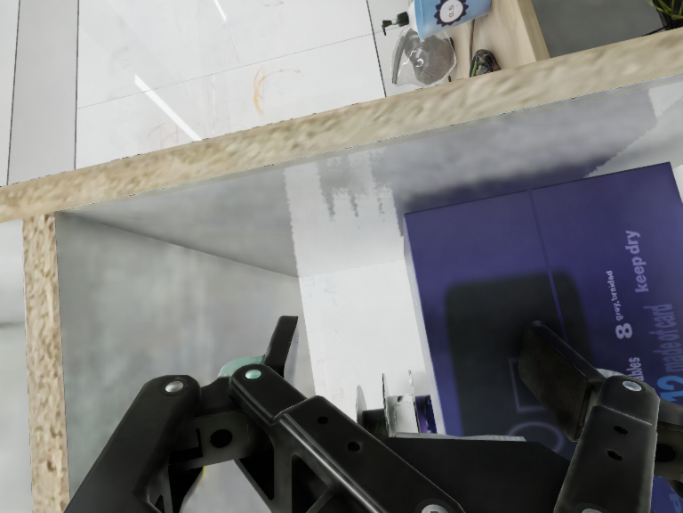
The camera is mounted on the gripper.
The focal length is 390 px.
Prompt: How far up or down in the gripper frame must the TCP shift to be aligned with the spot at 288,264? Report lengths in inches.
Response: The TCP, moving up or down in the end effector's frame to center on the spot at 288,264, needs to go 0.7 inches down.

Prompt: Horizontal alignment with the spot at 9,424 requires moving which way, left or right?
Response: Horizontally, the spot at 9,424 is offset from the gripper to the left.

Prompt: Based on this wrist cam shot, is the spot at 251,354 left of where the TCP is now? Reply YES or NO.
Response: YES.

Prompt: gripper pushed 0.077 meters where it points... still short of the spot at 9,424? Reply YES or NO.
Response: YES.

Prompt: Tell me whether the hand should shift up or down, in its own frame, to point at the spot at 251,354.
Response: To aim directly at the spot at 251,354, the end effector must shift, in its own frame, down.

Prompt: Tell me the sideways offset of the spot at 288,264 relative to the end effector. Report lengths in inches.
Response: The left/right displacement of the spot at 288,264 relative to the tool tip is 2.7 inches left.

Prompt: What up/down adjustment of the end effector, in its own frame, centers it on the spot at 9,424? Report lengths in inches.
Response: For the arm to point straight at the spot at 9,424, its up/down shift in the end effector's frame is 7.5 inches down.

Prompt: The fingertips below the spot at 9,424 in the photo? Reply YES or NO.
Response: NO.

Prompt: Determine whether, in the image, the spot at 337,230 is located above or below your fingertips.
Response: In the image, the spot at 337,230 is above the fingertips.

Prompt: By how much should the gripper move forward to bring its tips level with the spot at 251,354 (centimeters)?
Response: The forward offset of the spot at 251,354 from the gripper's fingertips along the gripper's pointing direction is 8.1 centimeters.

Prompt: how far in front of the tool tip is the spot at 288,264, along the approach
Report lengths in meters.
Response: The gripper's remaining advance to be level with the spot at 288,264 is 0.145 meters.

